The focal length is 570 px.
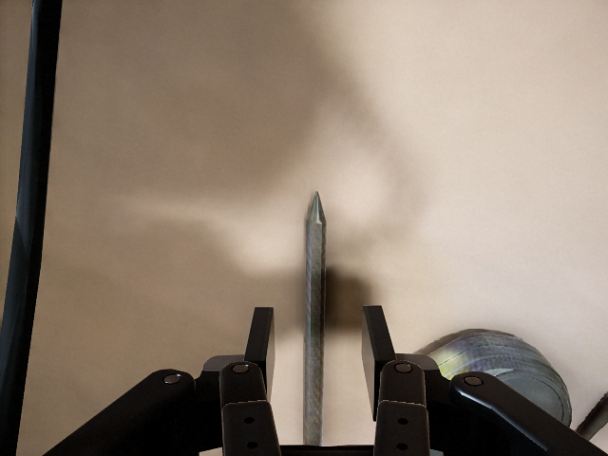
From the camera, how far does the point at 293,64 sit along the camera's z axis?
0.22 metres

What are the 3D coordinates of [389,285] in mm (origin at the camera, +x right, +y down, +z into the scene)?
(37, 25, 248)

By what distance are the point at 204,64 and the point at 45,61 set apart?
10.7 cm

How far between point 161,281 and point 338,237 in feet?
0.26

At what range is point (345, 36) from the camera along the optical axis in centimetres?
21.7

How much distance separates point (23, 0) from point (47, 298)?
4.77 inches

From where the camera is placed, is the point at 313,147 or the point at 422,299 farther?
the point at 422,299

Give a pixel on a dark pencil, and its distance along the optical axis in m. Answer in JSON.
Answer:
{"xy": [316, 310], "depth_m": 0.243}

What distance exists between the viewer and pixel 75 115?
22.5 cm

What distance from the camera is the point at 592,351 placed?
258 mm

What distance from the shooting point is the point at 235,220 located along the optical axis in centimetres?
23.9

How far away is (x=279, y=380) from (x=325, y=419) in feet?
0.10

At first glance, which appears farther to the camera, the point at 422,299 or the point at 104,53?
the point at 422,299

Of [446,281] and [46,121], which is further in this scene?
[446,281]

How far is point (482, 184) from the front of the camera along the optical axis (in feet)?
0.77

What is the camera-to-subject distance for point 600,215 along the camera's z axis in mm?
239

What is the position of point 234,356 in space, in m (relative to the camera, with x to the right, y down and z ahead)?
(-0.021, 0.039, 0.175)

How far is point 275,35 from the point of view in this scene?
216mm
